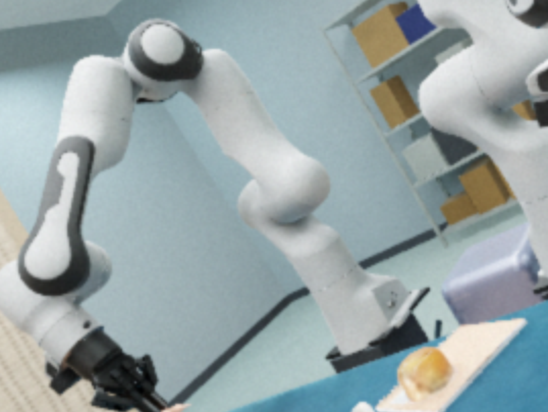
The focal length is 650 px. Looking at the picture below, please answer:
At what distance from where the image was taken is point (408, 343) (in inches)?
50.44

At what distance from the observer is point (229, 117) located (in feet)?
4.130

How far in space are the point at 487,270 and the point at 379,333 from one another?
246 mm

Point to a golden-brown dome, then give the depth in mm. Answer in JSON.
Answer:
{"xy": [428, 364], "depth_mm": 863}

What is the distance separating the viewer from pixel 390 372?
3.482 ft

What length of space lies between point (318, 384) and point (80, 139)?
0.588 metres

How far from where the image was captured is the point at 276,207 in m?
1.243

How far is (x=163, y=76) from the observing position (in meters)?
1.203

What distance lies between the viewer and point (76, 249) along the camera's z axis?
42.96 inches

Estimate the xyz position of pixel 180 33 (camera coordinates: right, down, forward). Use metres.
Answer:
(-0.149, -0.292, 1.201)

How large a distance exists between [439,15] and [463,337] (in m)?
0.489

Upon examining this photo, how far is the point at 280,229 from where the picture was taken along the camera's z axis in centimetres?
130.8

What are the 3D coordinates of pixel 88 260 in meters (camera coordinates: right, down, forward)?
(-0.279, 0.087, 1.108)

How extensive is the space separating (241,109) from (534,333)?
67.7 centimetres

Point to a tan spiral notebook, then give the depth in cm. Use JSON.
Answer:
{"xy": [471, 349], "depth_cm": 92.1}

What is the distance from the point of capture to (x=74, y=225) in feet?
3.620
